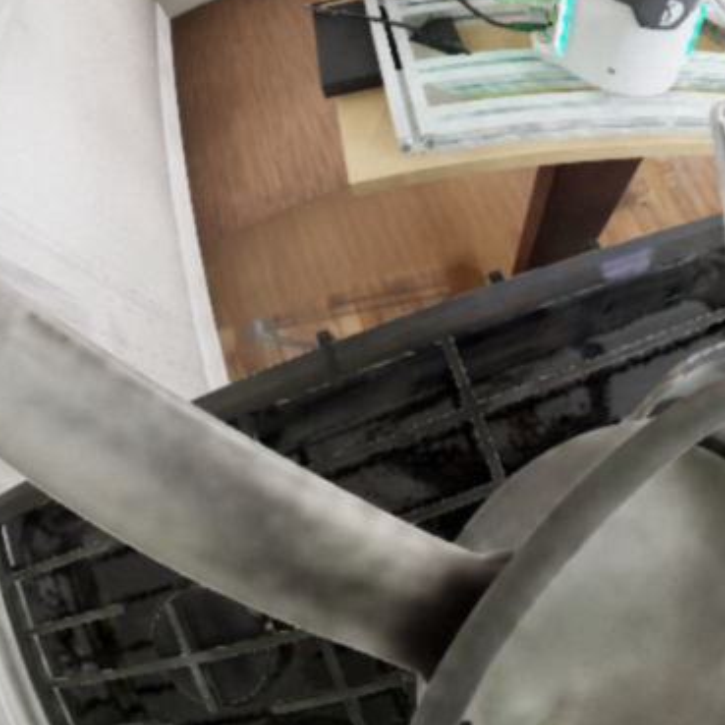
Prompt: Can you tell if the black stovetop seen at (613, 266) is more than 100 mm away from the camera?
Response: Yes.

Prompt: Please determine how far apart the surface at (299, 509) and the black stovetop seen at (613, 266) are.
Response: Approx. 323 mm.

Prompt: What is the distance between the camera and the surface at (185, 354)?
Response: Approx. 1177 mm.

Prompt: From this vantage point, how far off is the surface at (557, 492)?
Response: Approx. 84 mm.

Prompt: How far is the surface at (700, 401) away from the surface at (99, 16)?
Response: Approx. 1742 mm.

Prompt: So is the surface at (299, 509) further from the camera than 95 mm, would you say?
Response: No.

